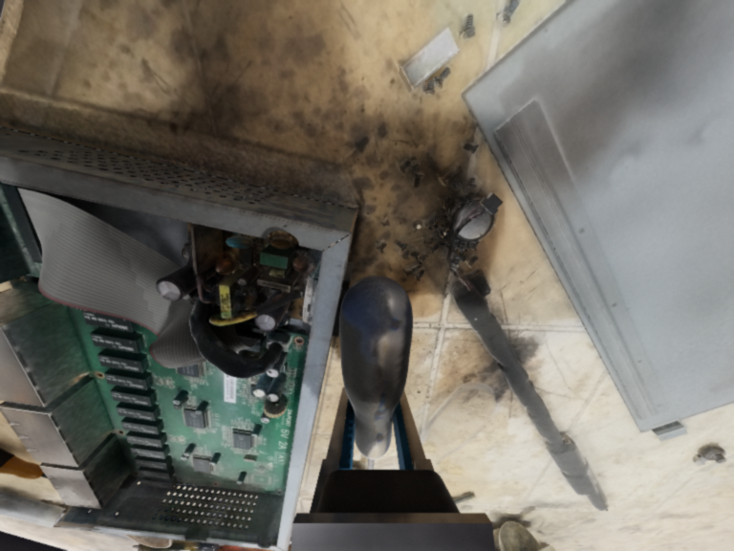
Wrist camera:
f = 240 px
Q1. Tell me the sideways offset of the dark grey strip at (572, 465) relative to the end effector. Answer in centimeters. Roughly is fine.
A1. It's 17 centimeters to the right.

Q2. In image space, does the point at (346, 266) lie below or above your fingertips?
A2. In the shot, the point at (346, 266) is above the fingertips.

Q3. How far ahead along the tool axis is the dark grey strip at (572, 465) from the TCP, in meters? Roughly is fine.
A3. The dark grey strip at (572, 465): 0.05 meters.

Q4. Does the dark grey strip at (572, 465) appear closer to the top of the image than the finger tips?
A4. No.

